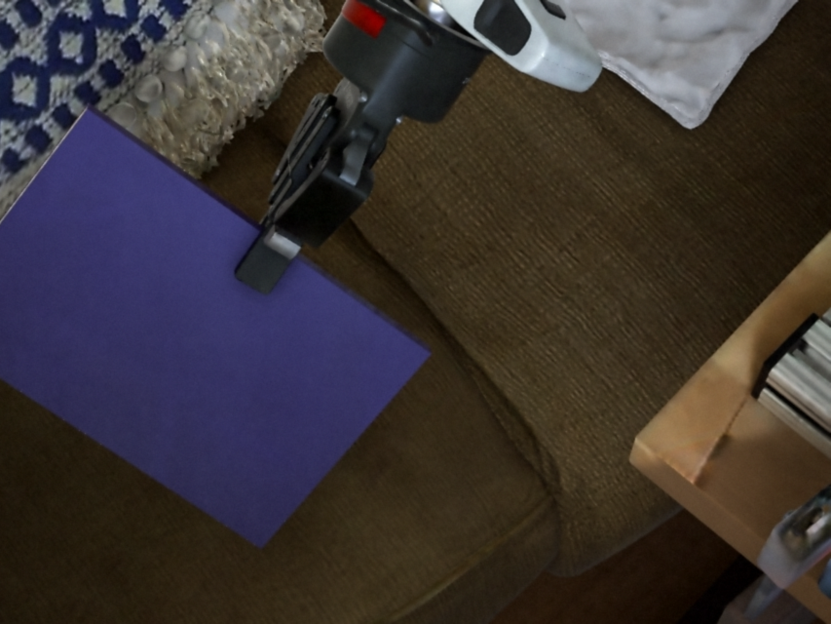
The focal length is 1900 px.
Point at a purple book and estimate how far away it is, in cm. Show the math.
Pixel: (252, 412)
Endpoints: (4, 213), (342, 454)
Apparent size = √((342 - 4)² + (454 - 213)²) = 415 px
Actual size ≈ 23.0 cm
Distance = focal length · actual size / apparent size = 1900 · 23.0 / 415 = 105.3 cm
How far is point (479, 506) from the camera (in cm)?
116.6
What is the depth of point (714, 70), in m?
1.276
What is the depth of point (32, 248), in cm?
100.5
